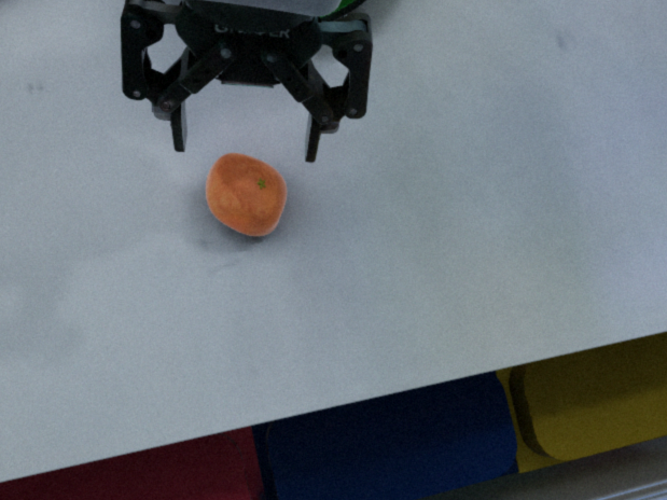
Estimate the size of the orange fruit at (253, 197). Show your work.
Actual size ≈ 6.0 cm
Opposite edges: (207, 179), (283, 209)
Size in the image = √((283 − 207)² + (209 − 179)²) = 82 px
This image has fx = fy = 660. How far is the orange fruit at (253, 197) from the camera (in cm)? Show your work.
Depth = focal length × actual size ÷ size in the image = 660 × 6.0 ÷ 82 = 48.3 cm
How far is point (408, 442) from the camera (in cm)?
73.1
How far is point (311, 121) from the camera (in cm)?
42.6
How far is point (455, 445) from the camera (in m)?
0.738
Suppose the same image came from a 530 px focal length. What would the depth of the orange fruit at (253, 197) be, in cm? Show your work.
Depth = focal length × actual size ÷ size in the image = 530 × 6.0 ÷ 82 = 38.8 cm
